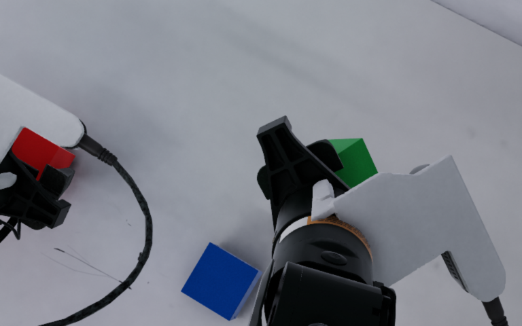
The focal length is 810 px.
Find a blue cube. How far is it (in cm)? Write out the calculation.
Position in the image: (221, 268)
Endpoints: (206, 307), (236, 256)
Apparent size = √((236 - 206)² + (307 - 256)²) = 59 px
Real size ≈ 5.0 cm
Depth = focal length × real size / apparent size = 810 × 5.0 / 59 = 68.6 cm
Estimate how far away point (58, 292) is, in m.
0.76
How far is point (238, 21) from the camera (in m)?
0.78
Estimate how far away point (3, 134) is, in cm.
61.1
